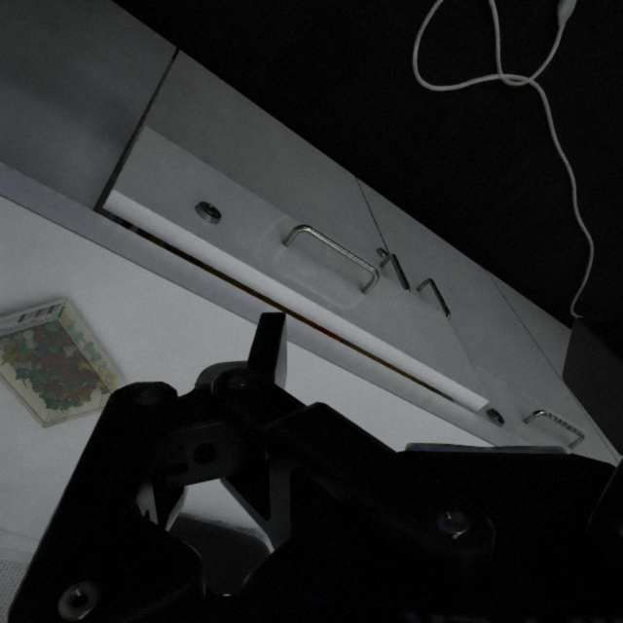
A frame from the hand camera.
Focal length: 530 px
Camera-to-pixel (x=396, y=57) range?
A) 112 cm B) 54 cm C) 232 cm
-> A
Pixel (x=575, y=259) vs pixel (x=511, y=48), which is nearer the lens?
A) pixel (x=511, y=48) B) pixel (x=575, y=259)
-> A
How far is pixel (x=467, y=582) from pixel (x=96, y=6)?
A) 173 cm B) 304 cm C) 99 cm D) 56 cm
-> C
What is the direct line distance between pixel (x=575, y=259) and pixel (x=496, y=372)?
A) 51 cm B) 85 cm
-> B
Is pixel (x=320, y=550) farther from the camera than pixel (x=96, y=6)?
A) No B) Yes
-> A
